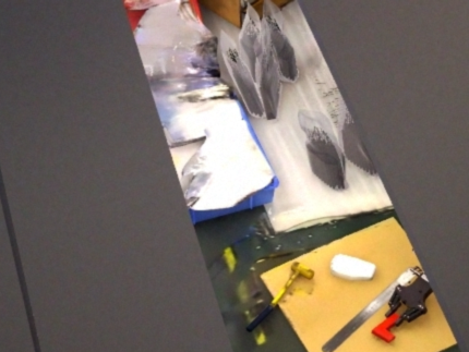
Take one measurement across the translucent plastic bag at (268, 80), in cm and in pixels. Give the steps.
Actual size ≈ 24.0 cm
Opposite edges: (258, 35), (277, 120)
Apparent size = √((277 − 258)² + (120 − 35)²) = 87 px
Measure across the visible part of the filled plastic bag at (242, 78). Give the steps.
Actual size ≈ 25.6 cm
Opposite edges: (220, 32), (261, 117)
Apparent size = √((261 − 220)² + (117 − 32)²) = 94 px
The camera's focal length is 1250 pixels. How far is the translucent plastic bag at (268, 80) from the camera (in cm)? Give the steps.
Distance = focal length × actual size / apparent size = 1250 × 24.0 / 87 = 344.8 cm
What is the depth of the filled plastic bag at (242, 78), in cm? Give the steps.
Distance = focal length × actual size / apparent size = 1250 × 25.6 / 94 = 340.4 cm
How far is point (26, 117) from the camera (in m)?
1.860
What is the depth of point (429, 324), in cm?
290.9
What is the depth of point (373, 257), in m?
3.049
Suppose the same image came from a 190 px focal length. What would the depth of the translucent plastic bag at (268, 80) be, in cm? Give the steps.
Distance = focal length × actual size / apparent size = 190 × 24.0 / 87 = 52.4 cm
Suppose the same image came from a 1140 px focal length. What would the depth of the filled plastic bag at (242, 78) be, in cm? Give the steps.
Distance = focal length × actual size / apparent size = 1140 × 25.6 / 94 = 310.5 cm
